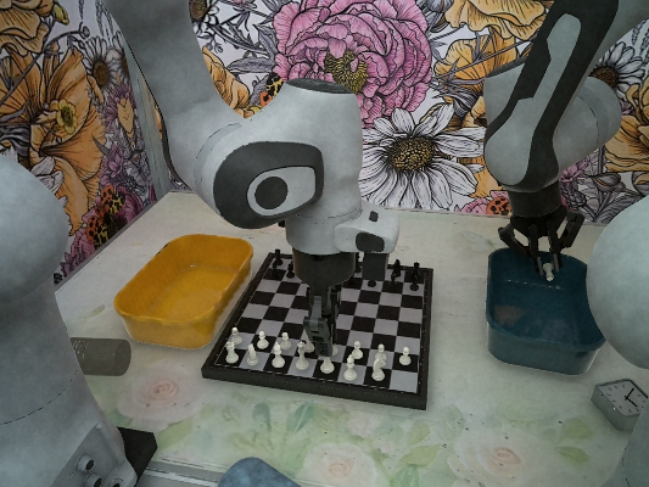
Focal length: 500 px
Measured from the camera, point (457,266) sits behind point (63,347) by 46.0 cm.
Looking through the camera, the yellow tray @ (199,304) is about 84.7 cm away.
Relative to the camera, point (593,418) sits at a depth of 62.9 cm.
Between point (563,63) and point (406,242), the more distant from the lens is point (406,242).
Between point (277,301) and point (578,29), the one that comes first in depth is point (578,29).
